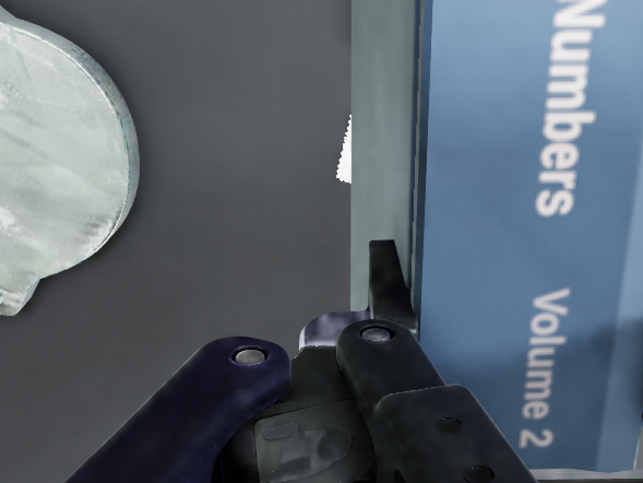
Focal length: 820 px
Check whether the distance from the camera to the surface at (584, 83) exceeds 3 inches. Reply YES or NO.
YES
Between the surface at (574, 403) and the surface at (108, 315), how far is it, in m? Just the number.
0.402
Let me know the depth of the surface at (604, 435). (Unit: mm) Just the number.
141
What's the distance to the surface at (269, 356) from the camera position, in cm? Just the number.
11.6
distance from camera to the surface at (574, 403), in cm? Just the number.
13.8
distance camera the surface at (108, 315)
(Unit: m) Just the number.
0.501
